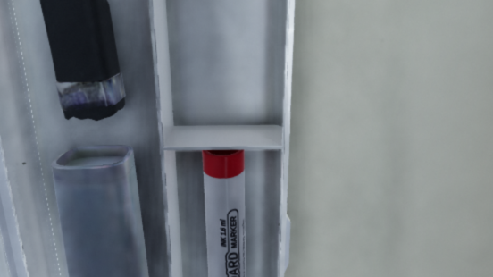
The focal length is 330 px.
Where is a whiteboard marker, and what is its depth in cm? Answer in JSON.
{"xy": [214, 163], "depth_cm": 10.5}
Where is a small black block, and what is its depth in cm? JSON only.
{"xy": [92, 24], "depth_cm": 9.1}
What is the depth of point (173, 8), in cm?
10.6
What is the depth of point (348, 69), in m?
0.114
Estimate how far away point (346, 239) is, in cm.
13.1
